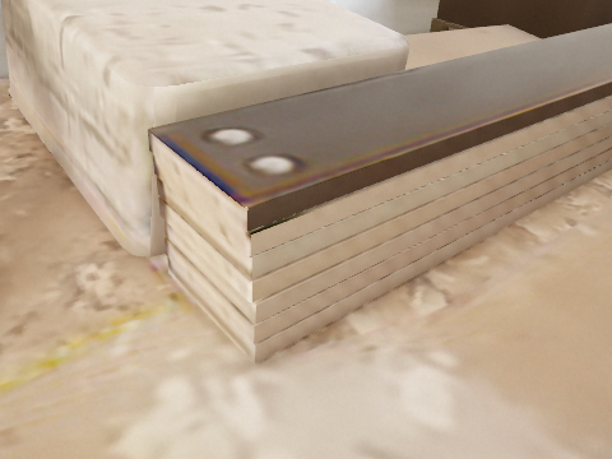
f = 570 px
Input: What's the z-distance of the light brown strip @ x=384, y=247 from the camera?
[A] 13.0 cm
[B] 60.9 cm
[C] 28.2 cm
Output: C
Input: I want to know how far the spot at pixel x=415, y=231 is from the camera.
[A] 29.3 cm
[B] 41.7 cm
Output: A
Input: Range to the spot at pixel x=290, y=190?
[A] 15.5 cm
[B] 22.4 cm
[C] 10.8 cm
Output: B
